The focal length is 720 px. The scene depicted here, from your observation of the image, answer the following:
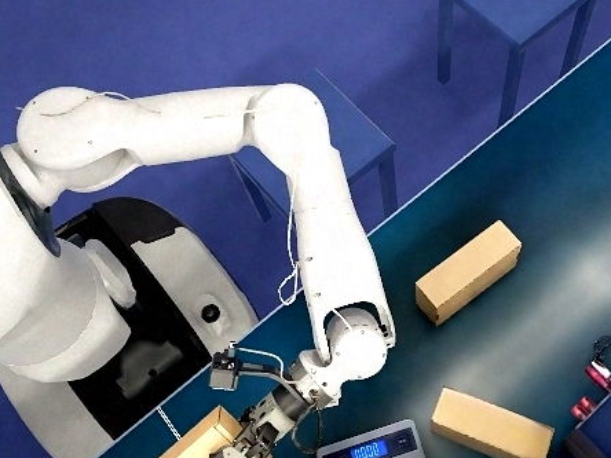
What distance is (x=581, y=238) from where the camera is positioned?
4.354 ft

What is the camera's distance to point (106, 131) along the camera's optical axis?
36.99 inches

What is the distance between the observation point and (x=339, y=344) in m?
0.942

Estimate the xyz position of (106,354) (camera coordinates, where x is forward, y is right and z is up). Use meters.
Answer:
(1.376, -0.367, -0.232)

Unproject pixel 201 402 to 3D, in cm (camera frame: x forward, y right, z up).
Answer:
(131.5, -18.4, -31.1)

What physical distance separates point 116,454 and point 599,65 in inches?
48.39

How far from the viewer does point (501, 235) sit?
123.9 cm

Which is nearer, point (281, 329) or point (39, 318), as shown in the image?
point (39, 318)

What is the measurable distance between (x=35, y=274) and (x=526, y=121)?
3.231ft

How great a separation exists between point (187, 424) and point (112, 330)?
214mm

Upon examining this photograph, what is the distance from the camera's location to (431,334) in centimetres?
129.8

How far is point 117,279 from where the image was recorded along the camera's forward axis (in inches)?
54.54

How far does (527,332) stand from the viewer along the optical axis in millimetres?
1271

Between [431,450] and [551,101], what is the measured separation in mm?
755

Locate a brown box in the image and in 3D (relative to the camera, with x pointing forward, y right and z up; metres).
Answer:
[530,444], at (1.084, 0.348, -0.334)

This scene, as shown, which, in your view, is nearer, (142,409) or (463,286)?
(463,286)

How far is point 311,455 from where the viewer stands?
1245mm

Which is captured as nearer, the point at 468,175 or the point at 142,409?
the point at 468,175
